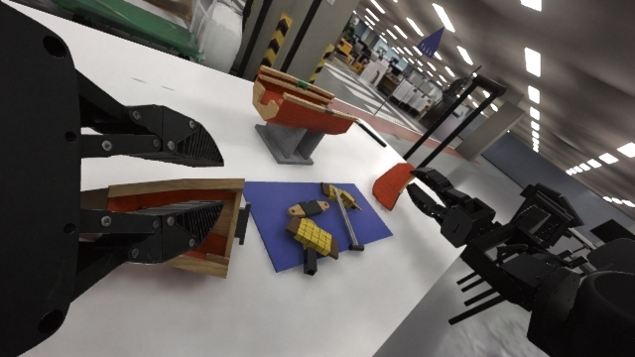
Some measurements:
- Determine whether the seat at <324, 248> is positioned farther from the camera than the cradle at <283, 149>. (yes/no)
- no
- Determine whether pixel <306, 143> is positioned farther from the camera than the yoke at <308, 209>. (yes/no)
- yes
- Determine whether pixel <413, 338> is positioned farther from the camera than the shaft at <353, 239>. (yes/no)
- yes
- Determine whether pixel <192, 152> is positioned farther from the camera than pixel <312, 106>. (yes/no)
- no
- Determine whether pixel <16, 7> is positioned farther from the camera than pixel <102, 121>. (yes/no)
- yes
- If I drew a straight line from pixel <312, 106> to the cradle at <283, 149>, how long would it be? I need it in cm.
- roughly 9.8 cm
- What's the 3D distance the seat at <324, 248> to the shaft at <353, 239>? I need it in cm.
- roughly 7.4 cm
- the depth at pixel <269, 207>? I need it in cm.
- roughly 30.1 cm
